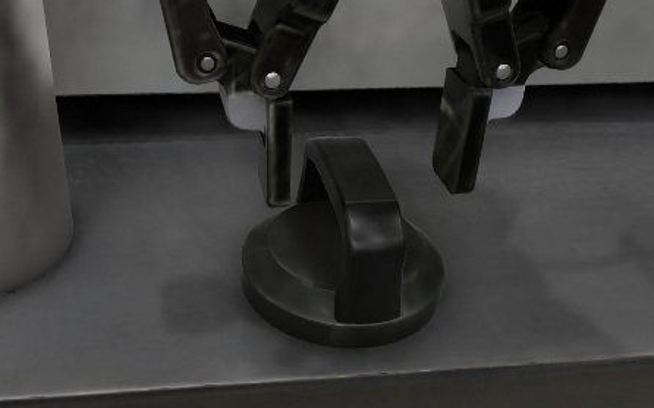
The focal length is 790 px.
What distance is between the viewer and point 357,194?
0.26 meters

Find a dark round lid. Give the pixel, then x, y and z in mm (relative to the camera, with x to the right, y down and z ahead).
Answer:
(330, 273), at (1, 24, 271)

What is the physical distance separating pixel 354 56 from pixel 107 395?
0.668 ft

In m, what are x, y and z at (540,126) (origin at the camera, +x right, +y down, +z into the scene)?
(0.113, -0.041, 0.420)

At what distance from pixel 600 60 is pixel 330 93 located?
142 mm

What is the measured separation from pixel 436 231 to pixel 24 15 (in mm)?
177

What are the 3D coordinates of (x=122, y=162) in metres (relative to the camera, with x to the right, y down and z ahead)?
(-0.092, -0.019, 0.358)

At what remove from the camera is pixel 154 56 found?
35.7 centimetres

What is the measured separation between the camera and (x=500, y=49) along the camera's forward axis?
0.23 metres

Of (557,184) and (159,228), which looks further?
(557,184)

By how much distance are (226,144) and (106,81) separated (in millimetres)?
62

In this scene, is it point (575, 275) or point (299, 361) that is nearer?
point (299, 361)

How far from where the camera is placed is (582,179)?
37.6 cm

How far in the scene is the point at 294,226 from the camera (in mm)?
293

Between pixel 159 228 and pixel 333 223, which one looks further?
pixel 159 228

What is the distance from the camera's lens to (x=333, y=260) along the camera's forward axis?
277 mm

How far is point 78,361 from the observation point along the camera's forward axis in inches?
9.91

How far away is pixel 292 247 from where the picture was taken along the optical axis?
0.28 meters
